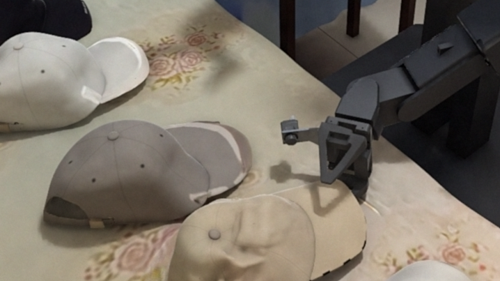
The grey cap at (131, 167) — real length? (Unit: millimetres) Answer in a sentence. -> At its longest, the grey cap at (131, 167) measures roughly 283 millimetres.
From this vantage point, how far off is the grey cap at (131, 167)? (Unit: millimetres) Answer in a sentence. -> The camera is separated from the grey cap at (131, 167) by 1047 millimetres.
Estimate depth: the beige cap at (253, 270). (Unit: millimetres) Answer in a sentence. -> The camera sees the beige cap at (253, 270) at a depth of 953 millimetres.
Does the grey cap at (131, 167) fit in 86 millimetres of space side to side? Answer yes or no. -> No
